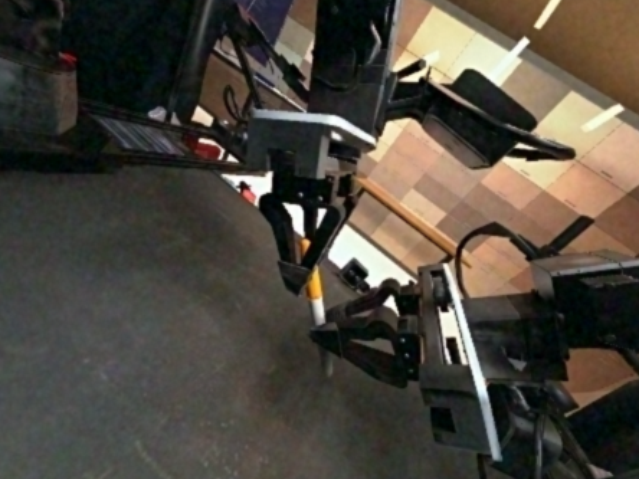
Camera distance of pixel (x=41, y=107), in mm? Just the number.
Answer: 256
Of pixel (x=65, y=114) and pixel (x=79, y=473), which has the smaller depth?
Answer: pixel (x=79, y=473)
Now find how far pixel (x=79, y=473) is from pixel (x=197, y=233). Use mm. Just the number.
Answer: 278
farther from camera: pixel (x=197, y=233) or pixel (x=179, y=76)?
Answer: pixel (x=179, y=76)
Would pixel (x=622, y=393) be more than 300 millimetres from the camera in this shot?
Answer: yes
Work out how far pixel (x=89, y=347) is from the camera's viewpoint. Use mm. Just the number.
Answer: 173
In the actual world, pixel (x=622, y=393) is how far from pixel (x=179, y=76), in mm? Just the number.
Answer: 1299
